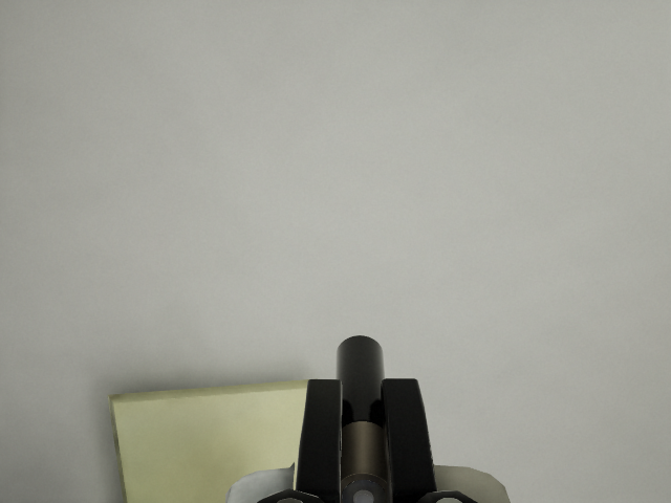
1. Not the pixel distance, the real one: how far is pixel 317,52 from pixel 426,323?
102 mm.
2. ok so pixel 405,447 and pixel 314,321, which one is further away from the camera in this shot
Pixel 314,321.
3. What is the distance between the camera and pixel 275,323?
286 mm.
4. Any idea how far pixel 405,447 is from pixel 36,459?
210 mm.
5. How far does pixel 665,475 lie from the point of view of this shot?
293 mm.
6. Along the viewing direction, how far away is pixel 317,52?
269 mm.
